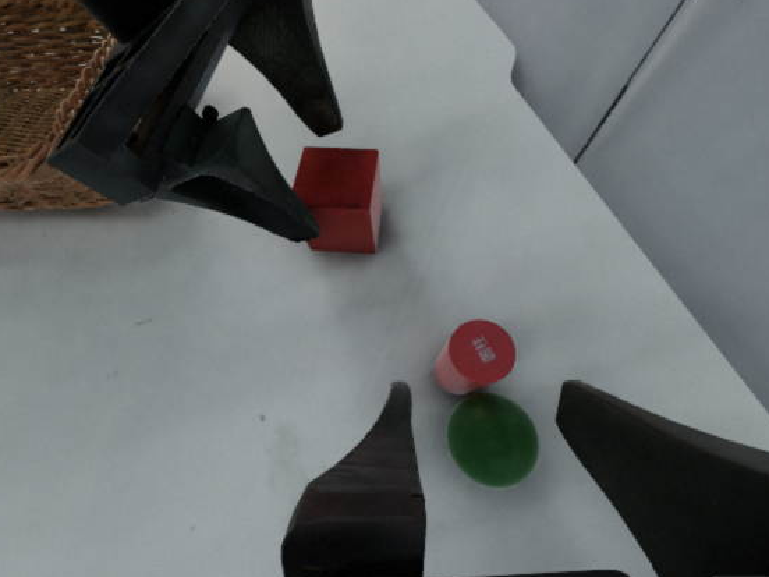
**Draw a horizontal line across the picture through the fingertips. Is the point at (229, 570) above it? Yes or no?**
no

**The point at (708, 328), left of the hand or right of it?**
right

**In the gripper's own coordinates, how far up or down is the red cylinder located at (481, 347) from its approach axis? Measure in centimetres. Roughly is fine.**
up by 2cm

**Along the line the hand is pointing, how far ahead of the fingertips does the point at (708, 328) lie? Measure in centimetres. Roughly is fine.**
~9cm

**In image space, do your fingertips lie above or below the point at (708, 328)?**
below

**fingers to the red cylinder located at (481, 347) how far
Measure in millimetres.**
~22mm

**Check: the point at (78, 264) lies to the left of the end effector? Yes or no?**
yes

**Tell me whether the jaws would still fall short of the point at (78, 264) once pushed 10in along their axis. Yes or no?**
no

